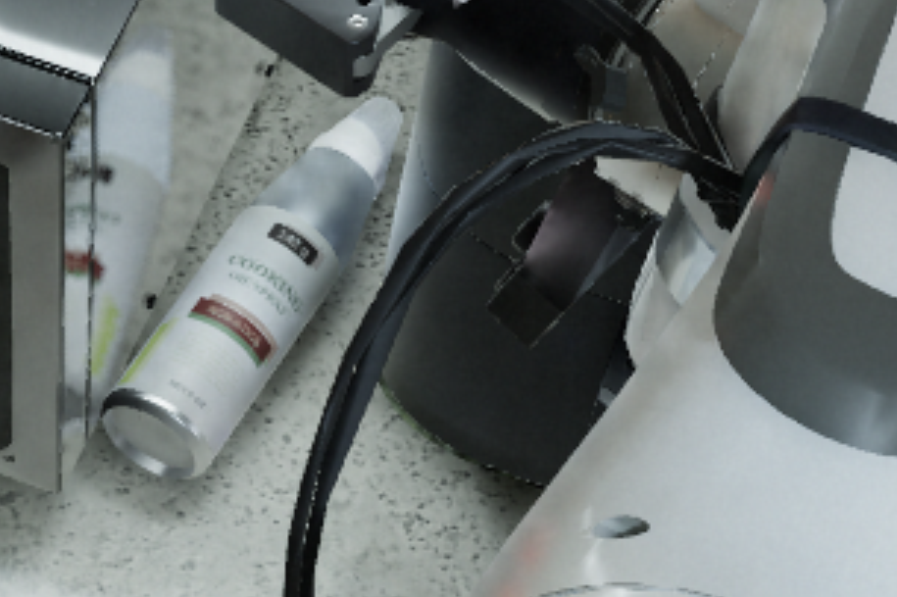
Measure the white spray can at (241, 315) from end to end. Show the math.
Actual span ≈ 21.0 cm
Edges: (135, 461), (396, 103)
Apparent span = √((396 - 135)² + (461 - 103)²) = 443 px
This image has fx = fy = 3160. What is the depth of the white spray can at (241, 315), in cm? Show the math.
Depth = focal length · actual span / apparent span = 3160 · 21.0 / 443 = 149.8 cm
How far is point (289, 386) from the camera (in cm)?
141.4
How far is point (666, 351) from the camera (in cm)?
66.4
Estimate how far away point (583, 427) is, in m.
1.351
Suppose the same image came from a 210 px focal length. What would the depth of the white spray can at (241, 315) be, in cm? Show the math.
Depth = focal length · actual span / apparent span = 210 · 21.0 / 443 = 10.0 cm
